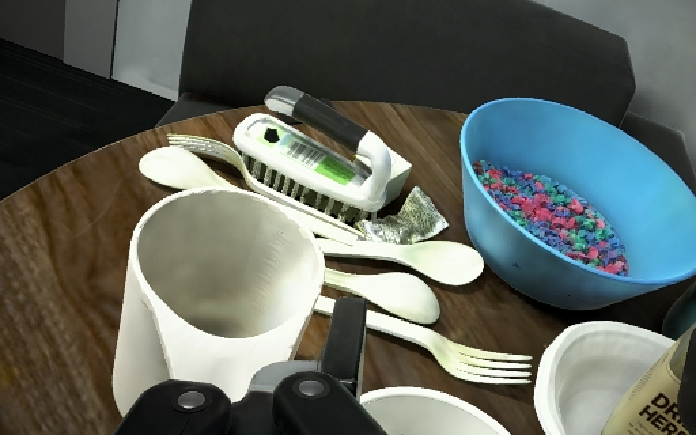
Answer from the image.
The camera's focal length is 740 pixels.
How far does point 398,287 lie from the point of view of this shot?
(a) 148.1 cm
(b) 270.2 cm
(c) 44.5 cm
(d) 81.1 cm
c
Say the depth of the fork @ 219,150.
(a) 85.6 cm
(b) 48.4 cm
b
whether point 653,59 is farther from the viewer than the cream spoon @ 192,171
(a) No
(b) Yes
b
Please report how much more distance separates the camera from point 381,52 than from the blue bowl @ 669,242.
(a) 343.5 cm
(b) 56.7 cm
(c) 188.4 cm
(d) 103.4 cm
d
